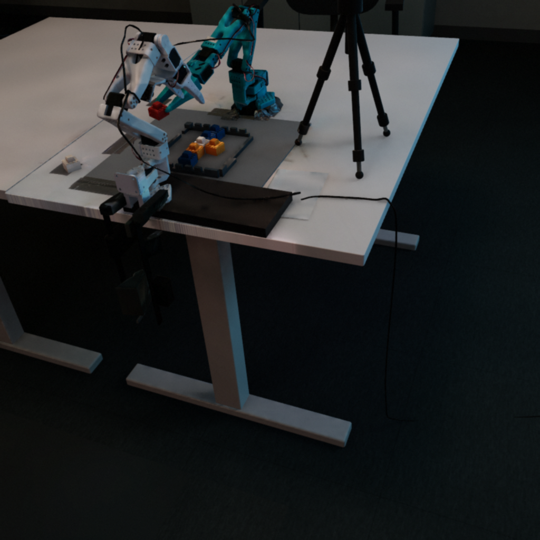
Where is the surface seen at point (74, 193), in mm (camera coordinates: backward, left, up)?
(-1301, 417, 163)

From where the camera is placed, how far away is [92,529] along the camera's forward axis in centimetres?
147.7

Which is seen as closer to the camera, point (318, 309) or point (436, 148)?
point (318, 309)

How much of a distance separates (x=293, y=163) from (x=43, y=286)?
1.303 meters

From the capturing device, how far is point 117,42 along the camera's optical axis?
2.115 m

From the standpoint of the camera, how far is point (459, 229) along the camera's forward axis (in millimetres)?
2364

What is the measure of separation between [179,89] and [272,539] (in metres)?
1.037

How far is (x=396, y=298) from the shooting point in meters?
2.072

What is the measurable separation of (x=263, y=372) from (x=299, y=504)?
0.447 metres

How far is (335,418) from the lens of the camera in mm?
1655

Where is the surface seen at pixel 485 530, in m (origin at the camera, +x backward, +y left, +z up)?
(-1.412, -0.500, -0.604)

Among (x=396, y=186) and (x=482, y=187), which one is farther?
(x=482, y=187)

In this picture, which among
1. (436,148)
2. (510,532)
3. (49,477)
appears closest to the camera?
(510,532)

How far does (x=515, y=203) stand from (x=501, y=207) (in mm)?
65

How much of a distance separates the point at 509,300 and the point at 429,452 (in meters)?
0.693

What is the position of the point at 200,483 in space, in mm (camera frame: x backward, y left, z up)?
(-1558, 179, -545)

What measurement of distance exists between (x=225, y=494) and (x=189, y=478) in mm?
109

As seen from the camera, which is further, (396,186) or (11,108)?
(11,108)

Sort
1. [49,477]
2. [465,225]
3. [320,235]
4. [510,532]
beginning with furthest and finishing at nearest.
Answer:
[465,225] → [49,477] → [510,532] → [320,235]

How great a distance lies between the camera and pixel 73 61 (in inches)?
78.14

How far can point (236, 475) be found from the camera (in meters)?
1.568

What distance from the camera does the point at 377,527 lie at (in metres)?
1.436

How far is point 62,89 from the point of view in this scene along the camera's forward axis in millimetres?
1791
